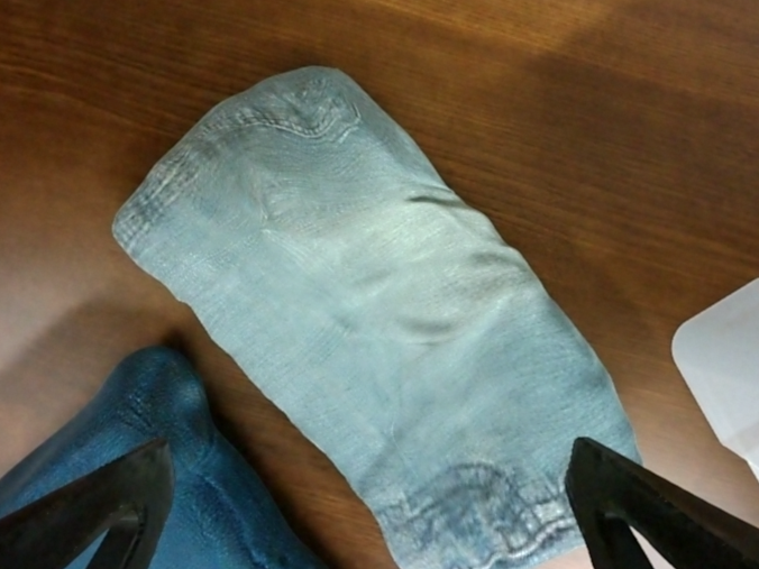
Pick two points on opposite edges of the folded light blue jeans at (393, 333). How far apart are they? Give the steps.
Actual span: about 24.3 cm
Edges: (204, 115), (578, 547)
Span in the image = sqrt((578 - 204)^2 + (547 - 115)^2) = 571 px
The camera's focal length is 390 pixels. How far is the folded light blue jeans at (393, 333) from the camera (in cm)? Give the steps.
Distance from the camera = focal length * actual span / span in the image = 390 * 24.3 / 571 = 16.6 cm
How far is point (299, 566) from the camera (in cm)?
18.0
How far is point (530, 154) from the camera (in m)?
0.22
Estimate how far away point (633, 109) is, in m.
0.22
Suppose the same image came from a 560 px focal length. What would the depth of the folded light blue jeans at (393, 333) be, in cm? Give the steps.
Distance from the camera = focal length * actual span / span in the image = 560 * 24.3 / 571 = 23.8 cm
